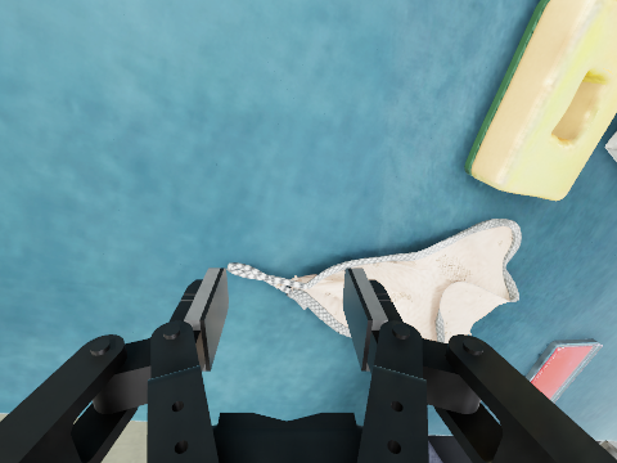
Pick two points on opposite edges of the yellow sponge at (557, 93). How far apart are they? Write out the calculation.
Real size ≈ 7.5 cm
Opposite edges: (508, 69), (610, 120)
Size in pixels = √((610 − 508)² + (120 − 69)²) = 114 px
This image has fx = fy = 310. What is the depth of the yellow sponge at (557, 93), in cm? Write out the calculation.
Depth = focal length × real size ÷ size in pixels = 310 × 7.5 ÷ 114 = 20.4 cm
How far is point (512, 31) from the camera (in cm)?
19.2
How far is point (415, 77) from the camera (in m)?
0.189
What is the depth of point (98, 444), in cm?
8.3
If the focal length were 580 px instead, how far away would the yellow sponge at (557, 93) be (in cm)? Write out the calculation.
Depth = focal length × real size ÷ size in pixels = 580 × 7.5 ÷ 114 = 38.2 cm
